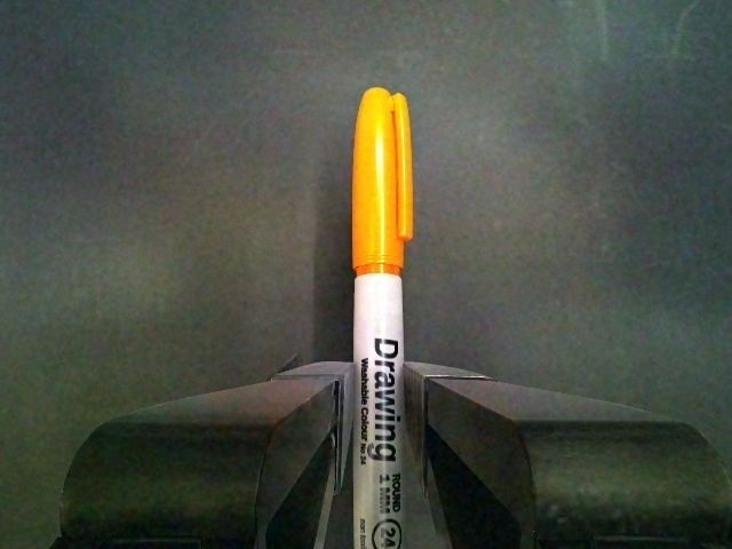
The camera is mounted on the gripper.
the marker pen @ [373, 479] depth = 11 cm
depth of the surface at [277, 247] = 17 cm
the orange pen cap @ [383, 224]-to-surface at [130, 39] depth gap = 7 cm
